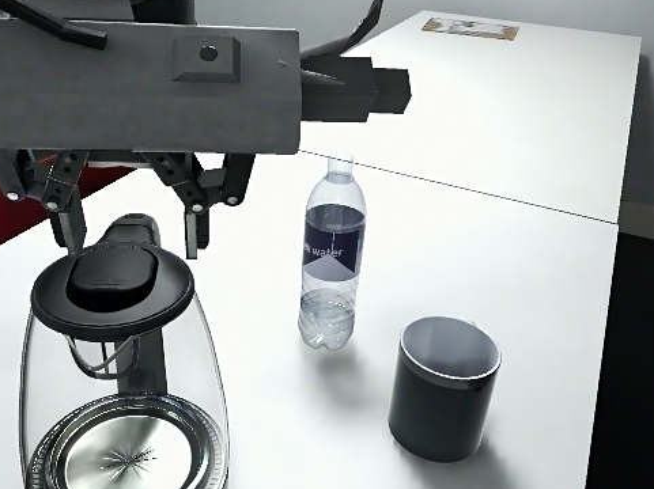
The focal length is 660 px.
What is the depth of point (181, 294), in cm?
44.2
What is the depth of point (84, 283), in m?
0.438
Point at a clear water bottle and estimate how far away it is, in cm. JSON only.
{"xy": [320, 264], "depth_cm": 66.8}
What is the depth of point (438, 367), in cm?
64.5
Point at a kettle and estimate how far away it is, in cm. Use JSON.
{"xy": [83, 458], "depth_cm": 43.3}
